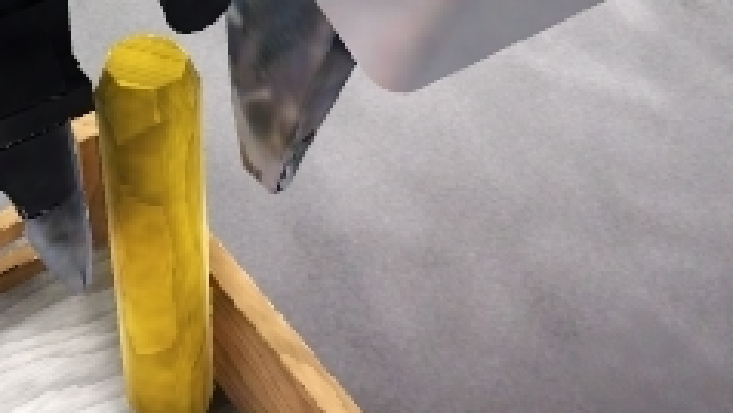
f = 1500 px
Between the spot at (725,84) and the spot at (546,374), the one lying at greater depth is the spot at (725,84).
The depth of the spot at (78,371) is 0.322m.
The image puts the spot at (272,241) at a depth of 0.409m.
